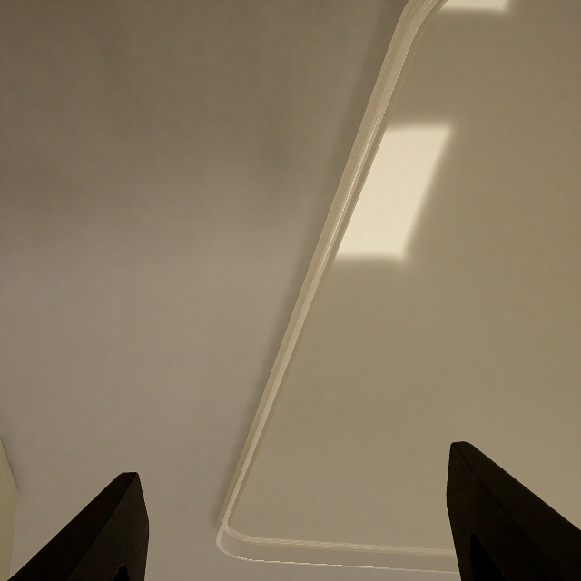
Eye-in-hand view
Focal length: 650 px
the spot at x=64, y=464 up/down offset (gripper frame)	Down: 86 mm
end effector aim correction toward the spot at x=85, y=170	Left: 47 mm, up: 37 mm
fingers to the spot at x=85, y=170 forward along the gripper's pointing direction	61 mm
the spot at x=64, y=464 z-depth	239 mm
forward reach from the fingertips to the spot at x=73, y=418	90 mm
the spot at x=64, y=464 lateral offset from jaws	Left: 83 mm
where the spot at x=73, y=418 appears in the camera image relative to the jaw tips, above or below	Above
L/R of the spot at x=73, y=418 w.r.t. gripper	Left
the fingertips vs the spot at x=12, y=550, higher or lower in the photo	Higher
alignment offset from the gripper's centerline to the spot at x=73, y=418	Left: 72 mm, down: 58 mm
